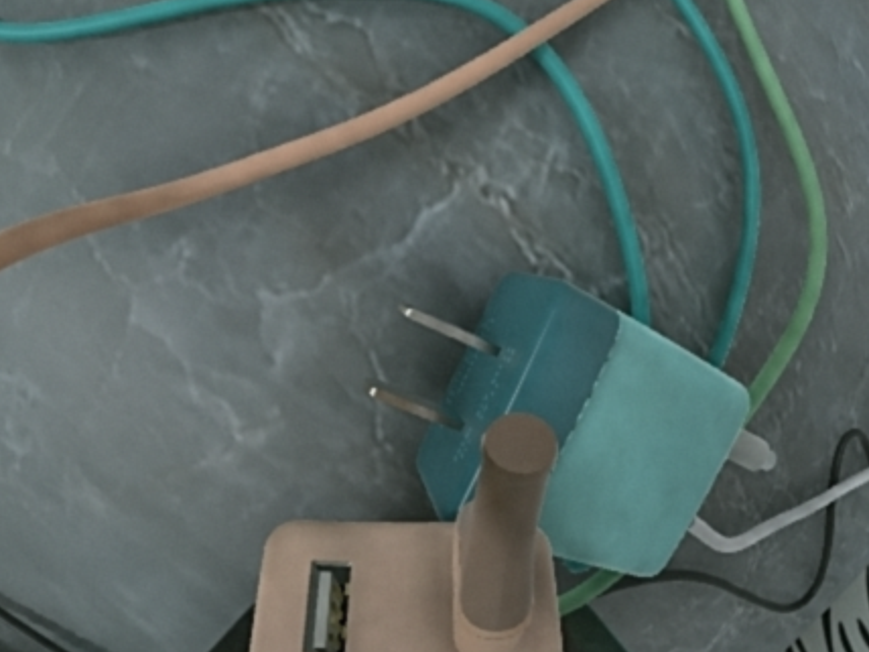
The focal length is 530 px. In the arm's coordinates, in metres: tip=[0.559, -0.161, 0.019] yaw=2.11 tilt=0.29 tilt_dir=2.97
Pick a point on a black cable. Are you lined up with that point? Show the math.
Black cable: at (679, 575)
Where the gripper would land: (410, 607)
Gap right in the picture ≈ 0.069 m
Gap up in the picture ≈ -0.007 m (measured parallel to the ground, though from here the point appears above the landing spot)
Picture right, in the arm's axes = (cos(yaw), sin(yaw)) = (cos(2.11), sin(2.11)) = (-0.513, 0.858)
Picture up, in the arm's axes = (-sin(yaw), cos(yaw)) = (-0.858, -0.513)
Move = gap right × picture right + gap up × picture up = 0.069 × (-0.513, 0.858) + (-0.007) × (-0.858, -0.513) = (-0.029, 0.063) m
Target = tip + move = (0.559, -0.161) + (-0.029, 0.063) = (0.530, -0.098) m
Length of the move = √((-0.029)² + 0.063²) = 0.069 m
Lined up (within 0.02 m)? 0.069 ≥ 0.02, so no
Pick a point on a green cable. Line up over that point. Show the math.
Green cable: at (800, 323)
Where the gripper would land: (410, 607)
Gap right in the picture ≈ 0.072 m
Gap up in the picture ≈ 0.060 m
Picture right, in the arm's axes = (cos(yaw), sin(yaw)) = (cos(2.11), sin(2.11)) = (-0.513, 0.858)
Picture up, in the arm's axes = (-sin(yaw), cos(yaw)) = (-0.858, -0.513)
Move = gap right × picture right + gap up × picture up = 0.072 × (-0.513, 0.858) + 0.060 × (-0.858, -0.513) = (-0.088, 0.031) m
Target = tip + move = (0.559, -0.161) + (-0.088, 0.031) = (0.471, -0.130) m
Length of the move = √((-0.088)² + 0.031²) = 0.093 m
Lined up already (within 0.02 m)? 0.093 ≥ 0.02, so no
